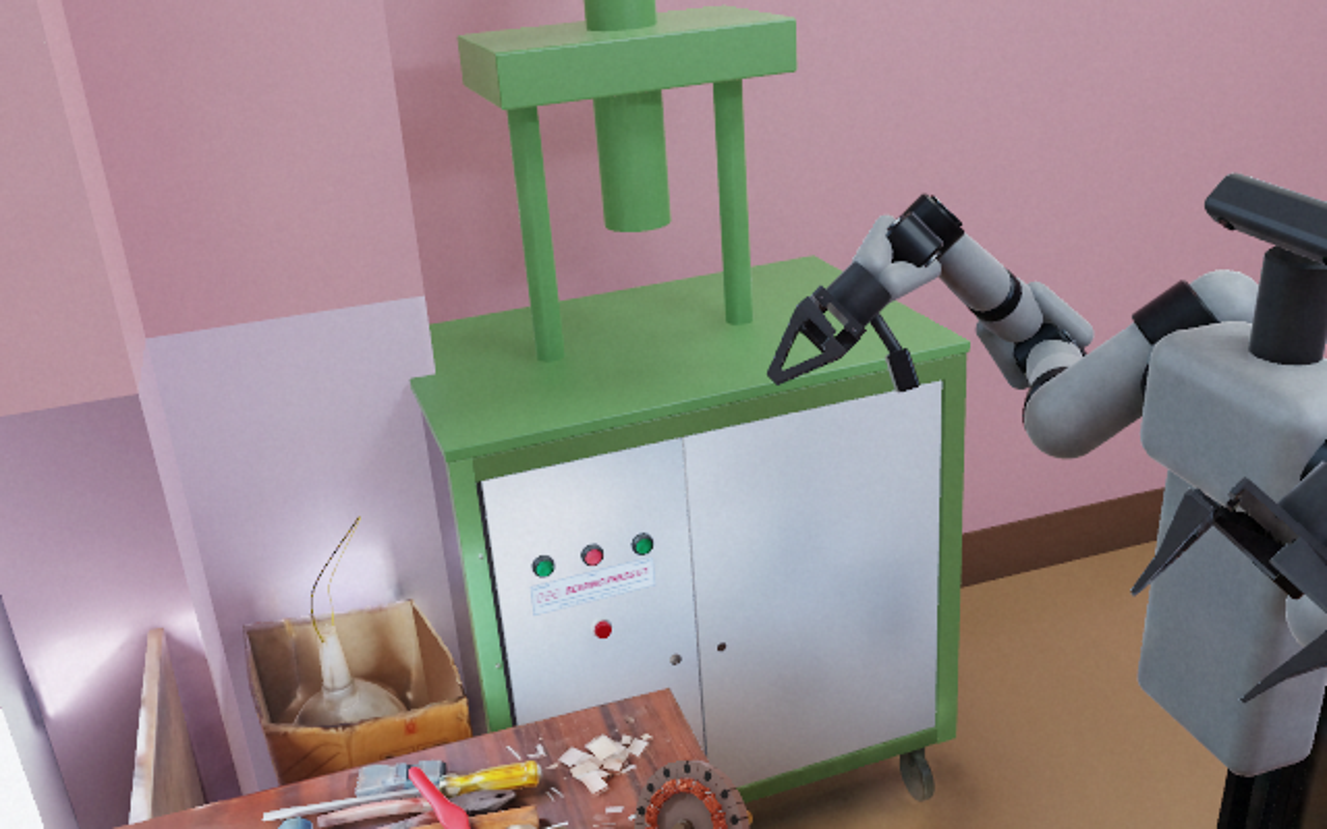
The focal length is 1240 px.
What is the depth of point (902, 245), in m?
1.275
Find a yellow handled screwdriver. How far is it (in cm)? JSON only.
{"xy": [521, 778], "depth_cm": 136.9}
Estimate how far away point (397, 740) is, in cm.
186.5
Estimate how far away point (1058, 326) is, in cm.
148.4
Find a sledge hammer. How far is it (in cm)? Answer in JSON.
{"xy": [529, 819], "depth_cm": 130.8}
